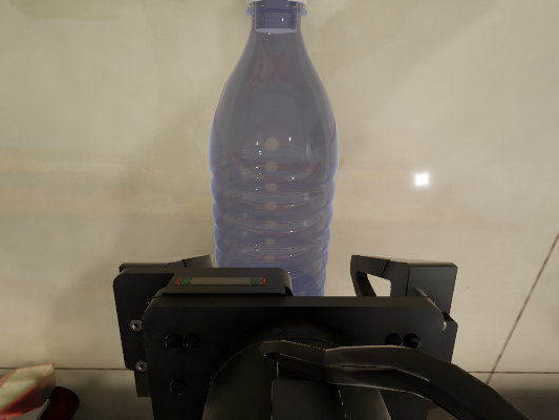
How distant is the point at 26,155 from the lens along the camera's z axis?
215mm

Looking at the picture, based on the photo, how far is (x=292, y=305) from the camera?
0.335ft

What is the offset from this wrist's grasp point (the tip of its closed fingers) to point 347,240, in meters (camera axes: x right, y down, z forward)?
(0.056, -0.011, 0.052)

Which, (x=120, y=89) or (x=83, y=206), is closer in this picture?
(x=120, y=89)

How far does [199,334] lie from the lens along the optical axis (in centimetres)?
10.3

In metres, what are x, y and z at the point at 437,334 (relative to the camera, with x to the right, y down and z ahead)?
(0.054, 0.042, 0.106)

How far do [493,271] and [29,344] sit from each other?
1.442ft

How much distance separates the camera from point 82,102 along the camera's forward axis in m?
0.202

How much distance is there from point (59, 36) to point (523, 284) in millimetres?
413

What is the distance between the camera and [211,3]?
184mm

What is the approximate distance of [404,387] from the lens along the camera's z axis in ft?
0.157

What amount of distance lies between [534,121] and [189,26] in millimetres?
247

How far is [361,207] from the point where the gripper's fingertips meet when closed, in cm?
8.5

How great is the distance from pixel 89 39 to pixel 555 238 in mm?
386

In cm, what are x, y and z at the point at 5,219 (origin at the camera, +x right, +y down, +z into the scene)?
(-21.7, 0.8, 23.4)

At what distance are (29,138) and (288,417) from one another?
25.0 cm

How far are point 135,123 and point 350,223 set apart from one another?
0.179 meters

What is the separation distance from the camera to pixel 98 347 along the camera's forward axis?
29.2 cm

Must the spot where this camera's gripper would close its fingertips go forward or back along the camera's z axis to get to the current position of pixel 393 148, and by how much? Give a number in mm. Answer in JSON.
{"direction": "forward", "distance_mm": 22}

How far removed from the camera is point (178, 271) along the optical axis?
0.120 meters

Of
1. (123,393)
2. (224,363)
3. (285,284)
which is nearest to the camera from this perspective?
(224,363)

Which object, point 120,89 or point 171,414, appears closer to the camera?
point 171,414

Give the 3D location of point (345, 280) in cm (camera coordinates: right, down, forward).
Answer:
(5.8, 6.3, 27.4)

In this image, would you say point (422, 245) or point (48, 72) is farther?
point (422, 245)

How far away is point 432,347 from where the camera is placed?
0.351ft

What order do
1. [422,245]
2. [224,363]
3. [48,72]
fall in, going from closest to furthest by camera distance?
1. [224,363]
2. [48,72]
3. [422,245]

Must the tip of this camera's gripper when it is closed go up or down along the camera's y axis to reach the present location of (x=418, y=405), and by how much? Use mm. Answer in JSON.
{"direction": "down", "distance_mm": 35}
